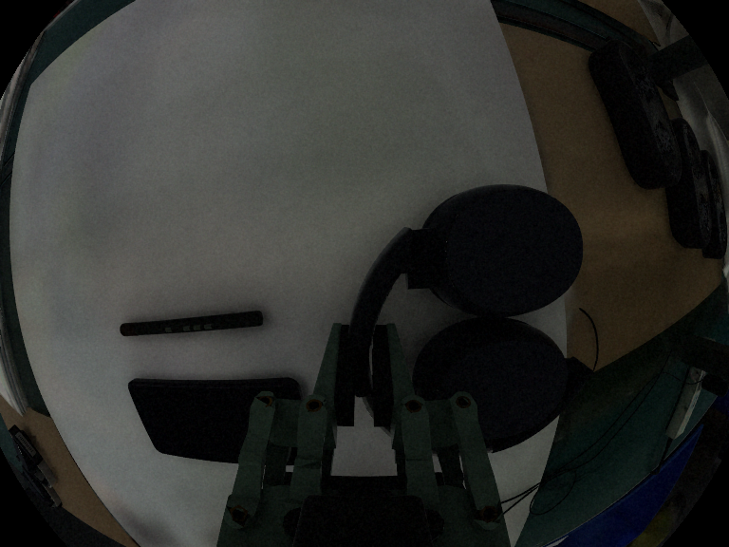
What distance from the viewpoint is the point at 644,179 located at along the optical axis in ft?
0.545

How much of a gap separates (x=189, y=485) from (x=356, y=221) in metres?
0.315

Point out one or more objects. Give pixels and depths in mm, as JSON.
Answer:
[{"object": "black headphones", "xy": [523, 369], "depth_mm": 130}]

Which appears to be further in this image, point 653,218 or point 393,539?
point 653,218

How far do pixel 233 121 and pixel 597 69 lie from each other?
34.8 centimetres

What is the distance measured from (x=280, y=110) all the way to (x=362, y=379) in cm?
18.0

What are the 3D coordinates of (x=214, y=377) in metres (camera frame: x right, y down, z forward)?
(-0.115, 0.079, 0.181)

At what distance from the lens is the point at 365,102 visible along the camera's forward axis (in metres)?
0.168

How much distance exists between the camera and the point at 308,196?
173 mm

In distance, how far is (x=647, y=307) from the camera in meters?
0.197

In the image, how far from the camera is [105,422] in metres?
0.181

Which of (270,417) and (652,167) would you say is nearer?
(270,417)

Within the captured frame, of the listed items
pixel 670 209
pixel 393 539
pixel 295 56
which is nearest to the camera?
pixel 393 539

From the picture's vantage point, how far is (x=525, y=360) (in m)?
0.130

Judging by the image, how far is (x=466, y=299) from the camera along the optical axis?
127 mm

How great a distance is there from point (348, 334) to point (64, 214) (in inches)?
12.41

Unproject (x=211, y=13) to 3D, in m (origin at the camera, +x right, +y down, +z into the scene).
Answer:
(-0.144, -0.244, 0.150)

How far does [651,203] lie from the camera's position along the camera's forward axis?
0.617ft
